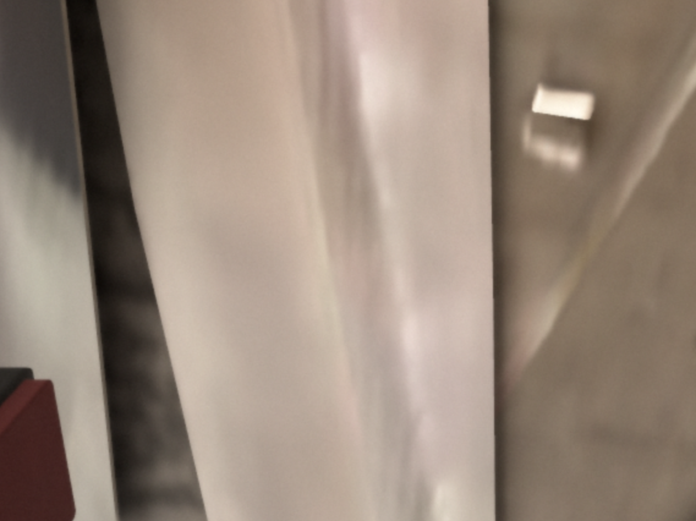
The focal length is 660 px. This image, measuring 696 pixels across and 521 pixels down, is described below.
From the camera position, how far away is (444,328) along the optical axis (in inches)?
5.46

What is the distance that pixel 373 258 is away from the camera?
133 millimetres

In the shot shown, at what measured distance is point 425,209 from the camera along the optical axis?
130 millimetres

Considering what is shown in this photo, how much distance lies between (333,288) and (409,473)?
48 millimetres

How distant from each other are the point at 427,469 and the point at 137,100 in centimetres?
9.9

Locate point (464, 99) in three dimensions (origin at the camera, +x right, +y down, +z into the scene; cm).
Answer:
(2.2, -3.0, 12.2)

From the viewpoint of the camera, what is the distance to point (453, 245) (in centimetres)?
13.2

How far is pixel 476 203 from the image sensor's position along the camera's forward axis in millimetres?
129

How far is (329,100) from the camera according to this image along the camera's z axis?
12.2 cm

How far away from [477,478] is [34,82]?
0.397ft

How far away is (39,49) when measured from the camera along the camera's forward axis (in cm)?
11.0

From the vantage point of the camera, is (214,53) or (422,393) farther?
(422,393)

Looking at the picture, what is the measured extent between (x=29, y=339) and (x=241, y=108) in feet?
0.20

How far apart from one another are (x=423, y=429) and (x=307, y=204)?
57 millimetres

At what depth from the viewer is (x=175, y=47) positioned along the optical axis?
118 mm

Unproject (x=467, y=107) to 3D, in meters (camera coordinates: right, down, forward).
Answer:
(0.023, -0.029, 0.123)

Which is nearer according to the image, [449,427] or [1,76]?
[1,76]

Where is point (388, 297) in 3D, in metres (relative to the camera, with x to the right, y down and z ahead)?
(0.008, 0.008, 0.136)

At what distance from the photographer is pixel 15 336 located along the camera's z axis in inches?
5.15

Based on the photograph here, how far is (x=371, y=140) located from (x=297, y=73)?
18mm
